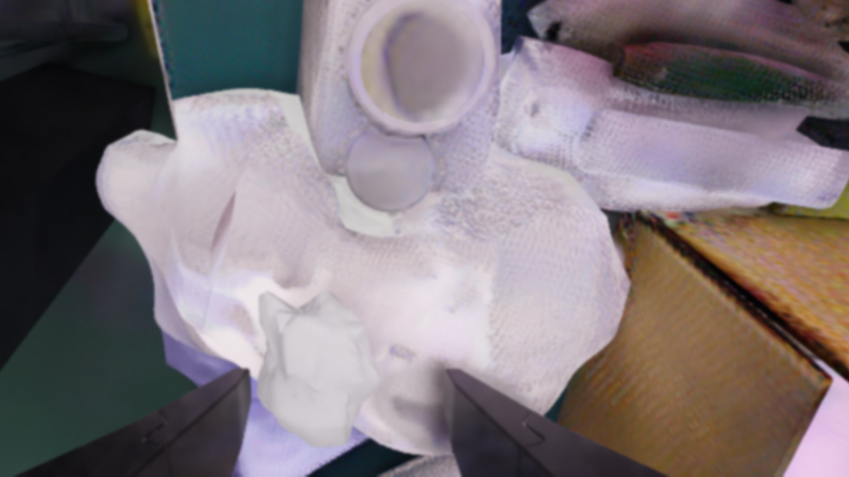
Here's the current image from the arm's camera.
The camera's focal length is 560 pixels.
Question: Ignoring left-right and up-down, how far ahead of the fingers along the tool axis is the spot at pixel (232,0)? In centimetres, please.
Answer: ~9 cm

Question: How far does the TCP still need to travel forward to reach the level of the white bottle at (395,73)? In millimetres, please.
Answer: ~17 mm

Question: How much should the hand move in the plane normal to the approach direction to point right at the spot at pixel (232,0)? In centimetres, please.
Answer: left by 4 cm, up by 10 cm

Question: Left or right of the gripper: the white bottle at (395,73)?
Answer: right

